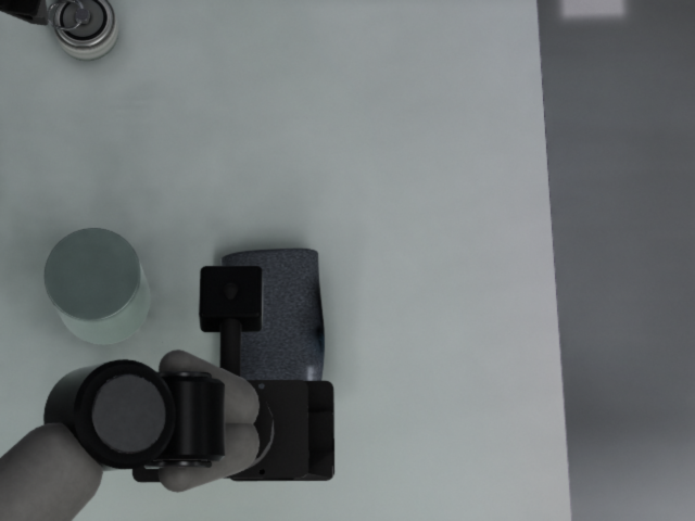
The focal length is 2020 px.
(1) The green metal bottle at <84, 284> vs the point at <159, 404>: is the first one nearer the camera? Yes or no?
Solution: no
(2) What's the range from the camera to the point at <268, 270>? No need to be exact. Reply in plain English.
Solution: Measured from the camera, the point at <268, 270> is 1.6 meters away.
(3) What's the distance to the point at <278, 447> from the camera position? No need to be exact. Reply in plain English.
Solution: The range from the camera to the point at <278, 447> is 1.3 meters.
